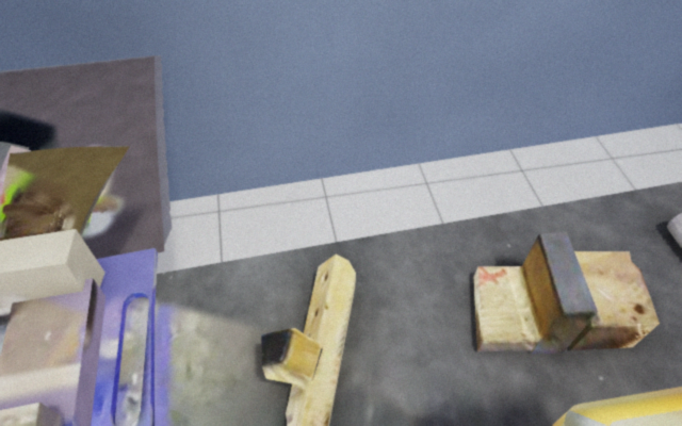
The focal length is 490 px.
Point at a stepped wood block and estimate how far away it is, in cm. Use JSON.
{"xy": [601, 306], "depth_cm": 23.7}
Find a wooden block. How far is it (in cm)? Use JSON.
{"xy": [318, 366], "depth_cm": 21.9}
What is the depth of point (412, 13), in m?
1.105
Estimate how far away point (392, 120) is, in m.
1.345
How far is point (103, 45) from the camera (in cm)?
100.2
